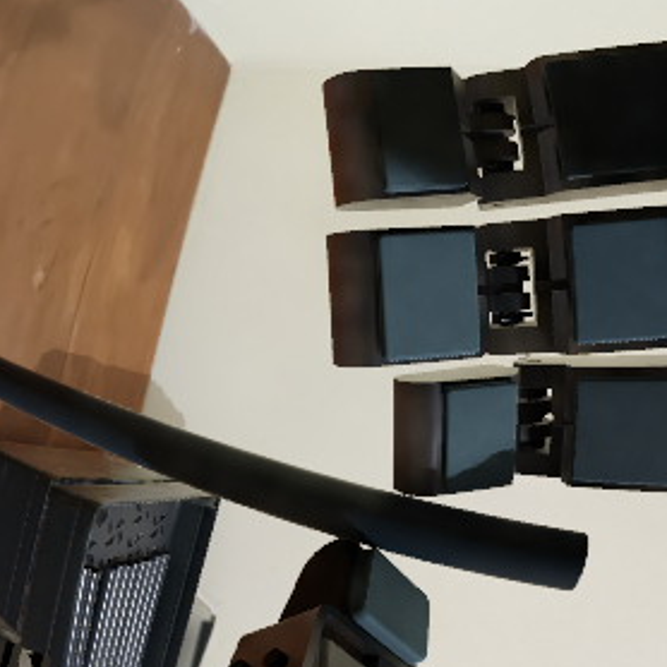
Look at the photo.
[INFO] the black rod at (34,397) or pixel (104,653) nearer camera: the black rod at (34,397)
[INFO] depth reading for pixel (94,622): 41 cm
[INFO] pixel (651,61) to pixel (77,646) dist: 51 cm
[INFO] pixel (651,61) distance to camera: 8 cm
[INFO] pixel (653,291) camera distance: 9 cm
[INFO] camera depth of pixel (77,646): 38 cm
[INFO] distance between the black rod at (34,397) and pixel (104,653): 42 cm
